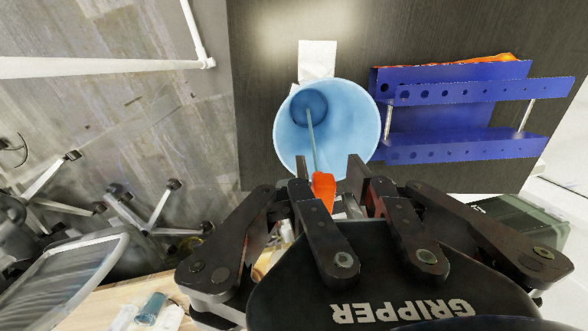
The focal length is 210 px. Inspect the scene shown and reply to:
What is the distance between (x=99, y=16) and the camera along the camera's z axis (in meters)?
1.006

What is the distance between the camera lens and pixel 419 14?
252 millimetres

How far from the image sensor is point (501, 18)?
25.7cm

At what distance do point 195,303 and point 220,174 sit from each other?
139.8 centimetres

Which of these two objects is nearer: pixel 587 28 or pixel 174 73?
pixel 587 28

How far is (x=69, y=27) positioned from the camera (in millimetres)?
1020

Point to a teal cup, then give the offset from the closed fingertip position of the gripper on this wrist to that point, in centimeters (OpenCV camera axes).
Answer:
(142, 318), offset (-60.6, 58.3, 62.8)

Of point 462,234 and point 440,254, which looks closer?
point 440,254

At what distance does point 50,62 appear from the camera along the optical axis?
1.299 ft

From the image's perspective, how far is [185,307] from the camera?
2.896 ft

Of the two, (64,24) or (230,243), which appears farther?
(64,24)

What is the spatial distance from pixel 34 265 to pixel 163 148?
2.428ft

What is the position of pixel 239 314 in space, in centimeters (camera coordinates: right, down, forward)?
(-1.7, 4.7, 6.5)

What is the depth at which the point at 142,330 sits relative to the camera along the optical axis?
3.079ft

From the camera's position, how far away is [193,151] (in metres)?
1.313

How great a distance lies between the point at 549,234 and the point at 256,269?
1322mm

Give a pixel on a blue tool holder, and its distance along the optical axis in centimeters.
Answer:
(410, 129), 31.2 centimeters

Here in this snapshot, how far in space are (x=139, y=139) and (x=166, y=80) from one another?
0.420 meters

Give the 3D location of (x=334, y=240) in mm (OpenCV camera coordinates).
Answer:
(14, 25, 70)
